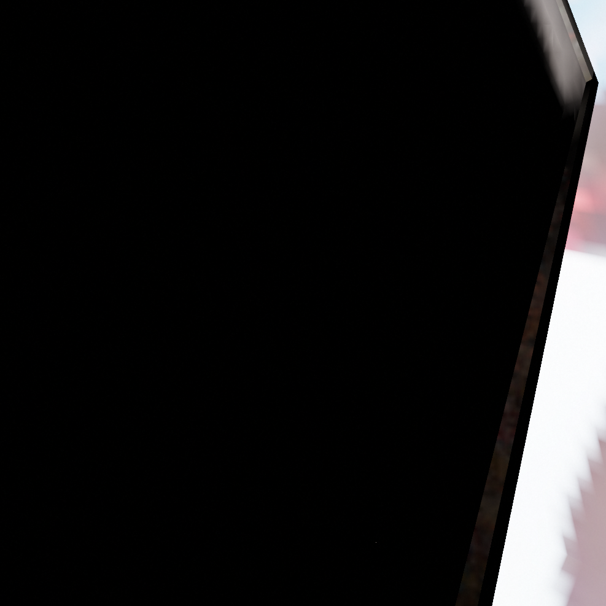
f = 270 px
Q: nearer the camera? the point at (417, 109) or the point at (158, 70)
A: The point at (158, 70)
Q: the camera and the point at (452, 190) more than 30 inches apart?
A: Yes
Q: Taking the point at (113, 322) as the reference, how far behind it is the point at (437, 253) in depth? Answer in inches. Spell it out.
A: Nineteen inches
